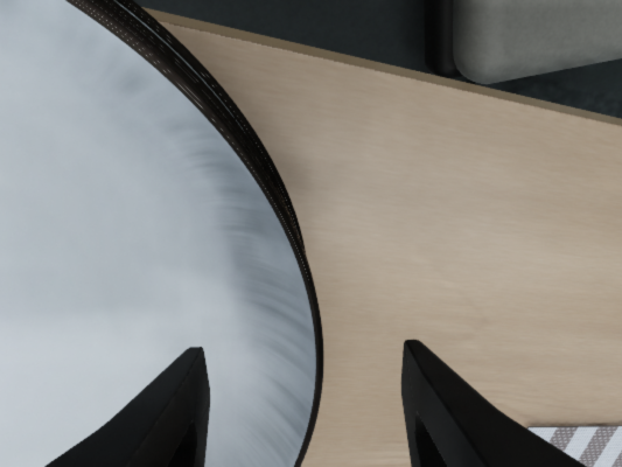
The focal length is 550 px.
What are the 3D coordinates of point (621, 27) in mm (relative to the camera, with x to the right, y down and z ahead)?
(382, -253, 673)

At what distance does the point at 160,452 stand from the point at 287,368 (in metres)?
0.047

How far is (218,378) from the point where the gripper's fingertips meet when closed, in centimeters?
3.3

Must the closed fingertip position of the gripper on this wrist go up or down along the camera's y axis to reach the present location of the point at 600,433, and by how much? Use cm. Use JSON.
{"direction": "down", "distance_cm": 6.1}

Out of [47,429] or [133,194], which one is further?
[47,429]

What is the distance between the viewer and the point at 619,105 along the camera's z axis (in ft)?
3.171

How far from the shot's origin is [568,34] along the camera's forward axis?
662 millimetres

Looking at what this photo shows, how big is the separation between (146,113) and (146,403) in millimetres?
51

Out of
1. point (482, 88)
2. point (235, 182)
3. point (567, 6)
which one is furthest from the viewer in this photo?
point (567, 6)

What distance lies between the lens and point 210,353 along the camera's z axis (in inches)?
5.35

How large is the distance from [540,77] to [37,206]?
0.939m

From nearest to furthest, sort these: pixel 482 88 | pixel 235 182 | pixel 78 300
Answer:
pixel 235 182 → pixel 78 300 → pixel 482 88

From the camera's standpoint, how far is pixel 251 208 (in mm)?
106

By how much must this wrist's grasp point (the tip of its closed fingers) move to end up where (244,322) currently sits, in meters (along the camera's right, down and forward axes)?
(-0.014, -0.007, 0.014)

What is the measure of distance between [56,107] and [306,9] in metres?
0.730

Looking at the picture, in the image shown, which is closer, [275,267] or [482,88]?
[275,267]

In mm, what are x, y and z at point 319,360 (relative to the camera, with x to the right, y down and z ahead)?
(2, 26, 115)

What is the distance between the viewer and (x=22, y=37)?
92mm

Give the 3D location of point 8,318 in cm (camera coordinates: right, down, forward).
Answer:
(-6.7, 1.9, 12.2)

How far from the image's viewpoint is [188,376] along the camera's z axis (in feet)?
0.320

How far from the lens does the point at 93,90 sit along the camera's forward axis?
10.0cm

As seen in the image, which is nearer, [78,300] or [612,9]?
[78,300]

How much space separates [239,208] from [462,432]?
0.059 m

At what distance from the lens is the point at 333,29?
0.793 metres

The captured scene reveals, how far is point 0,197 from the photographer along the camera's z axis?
0.110m

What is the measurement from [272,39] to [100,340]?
88mm

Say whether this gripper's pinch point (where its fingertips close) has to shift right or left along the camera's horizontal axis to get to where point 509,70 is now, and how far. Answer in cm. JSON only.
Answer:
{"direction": "right", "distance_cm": 24.4}
